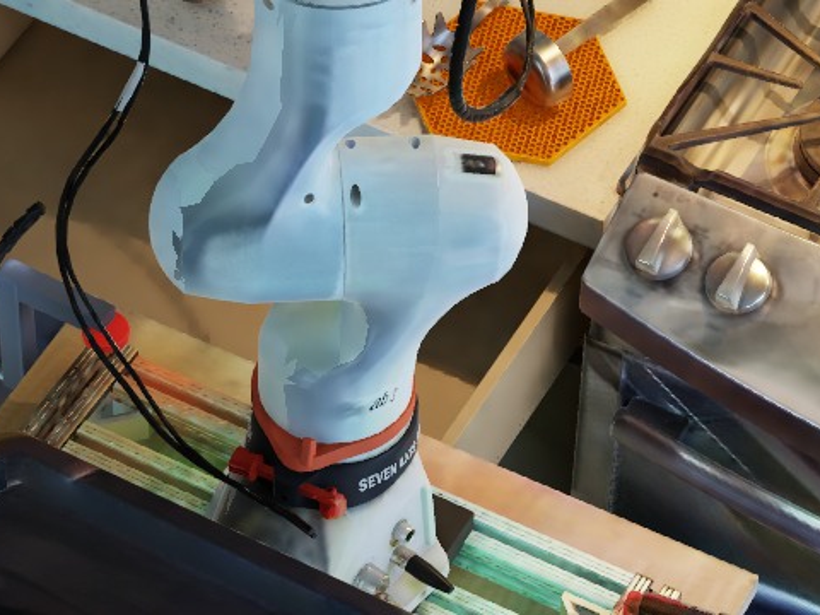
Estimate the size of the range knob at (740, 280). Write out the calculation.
Actual span ≈ 5.2 cm
Edges: (708, 297), (768, 267)
Span in pixels = √((768 − 708)² + (297 − 267)²) = 67 px
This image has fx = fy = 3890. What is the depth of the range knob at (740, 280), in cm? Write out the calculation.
Depth = focal length × actual span / span in pixels = 3890 × 5.2 / 67 = 301.9 cm
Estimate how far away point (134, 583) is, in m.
2.703
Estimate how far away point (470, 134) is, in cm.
319.5
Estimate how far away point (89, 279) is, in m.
3.345
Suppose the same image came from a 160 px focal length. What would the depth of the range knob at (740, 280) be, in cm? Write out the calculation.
Depth = focal length × actual span / span in pixels = 160 × 5.2 / 67 = 12.4 cm
